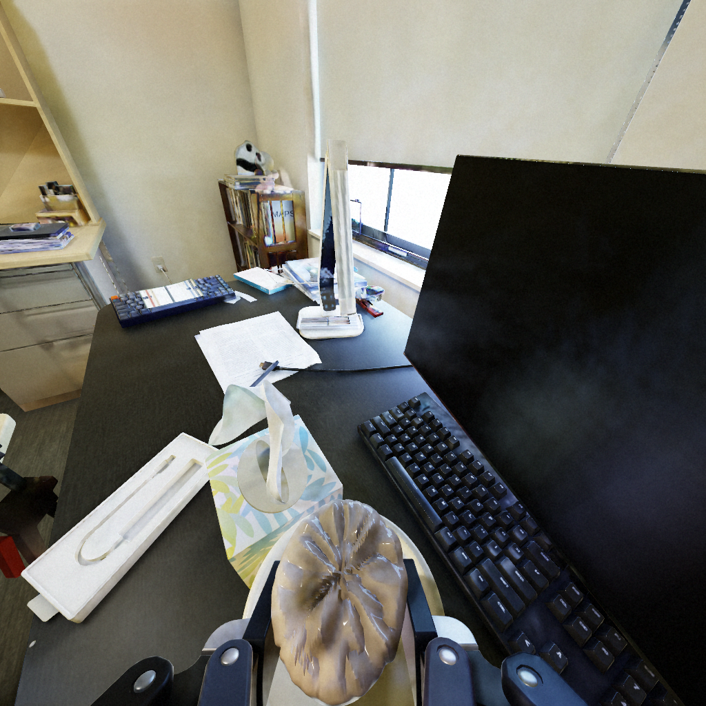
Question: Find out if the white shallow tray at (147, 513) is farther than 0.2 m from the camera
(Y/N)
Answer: Y.

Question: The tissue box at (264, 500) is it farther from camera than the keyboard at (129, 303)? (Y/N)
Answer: N.

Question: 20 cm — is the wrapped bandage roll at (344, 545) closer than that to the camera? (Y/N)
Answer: Y.

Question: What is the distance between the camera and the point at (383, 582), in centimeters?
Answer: Roughly 9.0 cm from the viewpoint.

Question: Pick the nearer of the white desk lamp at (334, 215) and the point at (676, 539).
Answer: Pretty sure it's the point at (676, 539).

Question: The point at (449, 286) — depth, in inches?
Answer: Depth: 14.5 in.

